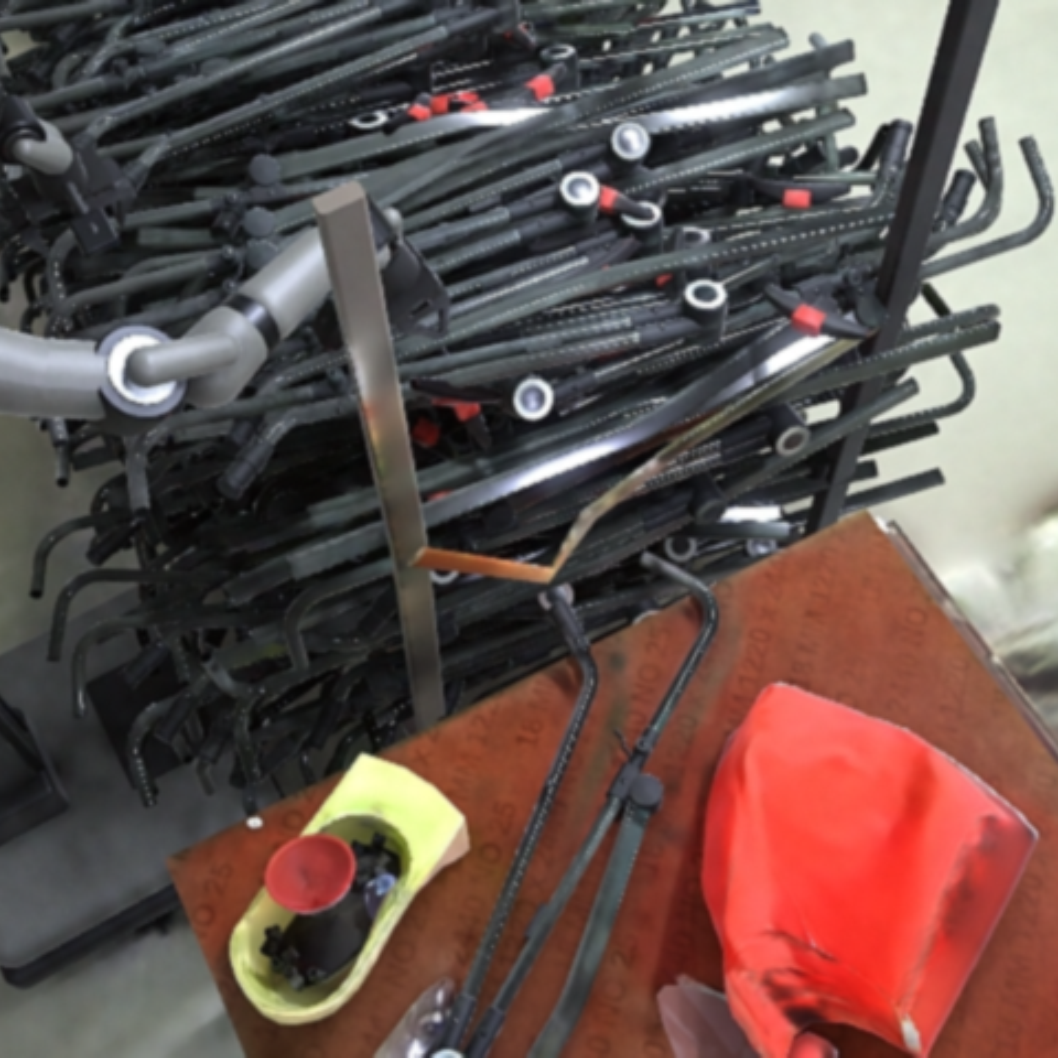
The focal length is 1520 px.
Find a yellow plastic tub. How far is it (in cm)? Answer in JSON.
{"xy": [422, 818], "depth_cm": 170.5}
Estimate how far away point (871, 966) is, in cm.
158.2
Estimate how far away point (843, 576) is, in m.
1.92
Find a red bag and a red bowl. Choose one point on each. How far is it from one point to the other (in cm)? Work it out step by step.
Red bag: at (851, 843), depth ~ 165.2 cm
Red bowl: at (314, 882), depth ~ 168.6 cm
Offset in the image plane ~ 59.2 cm
Depth offset = 168.6 - 165.2 = 3.4 cm
Distance = sqrt(offset in the image plane**2 + depth offset**2) = sqrt(59.2**2 + 3.4**2) = 59.3 cm
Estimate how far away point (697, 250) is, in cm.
179.3
